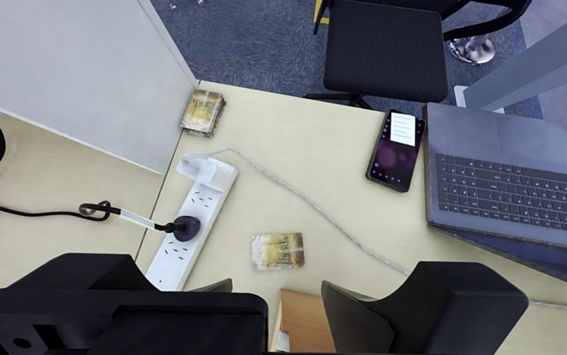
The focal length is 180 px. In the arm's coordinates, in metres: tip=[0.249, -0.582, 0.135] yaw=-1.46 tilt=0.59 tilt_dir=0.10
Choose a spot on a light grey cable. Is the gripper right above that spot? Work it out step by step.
Light grey cable: at (382, 259)
Spot straight below the gripper: (277, 252)
Gap right in the image ~ 0.173 m
Gap up in the image ~ -0.007 m
Image right, in the arm's axes = (cos(yaw), sin(yaw)) = (cos(-1.46), sin(-1.46)) = (0.111, -0.994)
Image up, in the arm's axes = (-sin(yaw), cos(yaw)) = (0.994, 0.111)
Move = gap right * image right + gap up * image up = 0.173 * (0.111, -0.994) + (-0.007) * (0.994, 0.111) = (0.012, -0.173) m
Goal = tip + move = (0.249, -0.582) + (0.012, -0.173) = (0.261, -0.755) m
Length of the move = sqrt(0.012**2 + (-0.173)**2) = 0.173 m
Lined up (within 0.02 m)? 0.173 >= 0.02, so no
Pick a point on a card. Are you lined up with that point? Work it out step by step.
Card: at (263, 251)
Spot straight below the gripper: (277, 252)
Gap right in the image ~ -0.024 m
Gap up in the image ~ 0.001 m
Image right, in the arm's axes = (cos(yaw), sin(yaw)) = (cos(-1.46), sin(-1.46)) = (0.111, -0.994)
Image up, in the arm's axes = (-sin(yaw), cos(yaw)) = (0.994, 0.111)
Move = gap right * image right + gap up * image up = -0.024 * (0.111, -0.994) + 0.001 * (0.994, 0.111) = (-0.002, 0.024) m
Goal = tip + move = (0.249, -0.582) + (-0.002, 0.024) = (0.247, -0.558) m
Length of the move = sqrt((-0.002)**2 + 0.024**2) = 0.024 m
Lined up (within 0.02 m)? 0.024 >= 0.02, so no
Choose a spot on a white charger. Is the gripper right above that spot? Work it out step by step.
White charger: at (199, 167)
Spot straight below the gripper: (277, 252)
Gap right in the image ~ -0.105 m
Gap up in the image ~ 0.114 m
Image right, in the arm's axes = (cos(yaw), sin(yaw)) = (cos(-1.46), sin(-1.46)) = (0.111, -0.994)
Image up, in the arm's axes = (-sin(yaw), cos(yaw)) = (0.994, 0.111)
Move = gap right * image right + gap up * image up = -0.105 * (0.111, -0.994) + 0.114 * (0.994, 0.111) = (0.102, 0.117) m
Goal = tip + move = (0.249, -0.582) + (0.102, 0.117) = (0.351, -0.465) m
Length of the move = sqrt(0.102**2 + 0.117**2) = 0.155 m
Lined up (within 0.02 m)? 0.155 >= 0.02, so no
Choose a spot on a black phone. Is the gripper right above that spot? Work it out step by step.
Black phone: at (398, 127)
Spot straight below the gripper: (277, 252)
Gap right in the image ~ 0.225 m
Gap up in the image ~ 0.231 m
Image right, in the arm's axes = (cos(yaw), sin(yaw)) = (cos(-1.46), sin(-1.46)) = (0.111, -0.994)
Image up, in the arm's axes = (-sin(yaw), cos(yaw)) = (0.994, 0.111)
Move = gap right * image right + gap up * image up = 0.225 * (0.111, -0.994) + 0.231 * (0.994, 0.111) = (0.255, -0.198) m
Goal = tip + move = (0.249, -0.582) + (0.255, -0.198) = (0.504, -0.780) m
Length of the move = sqrt(0.255**2 + (-0.198)**2) = 0.323 m
Lined up (within 0.02 m)? 0.323 >= 0.02, so no
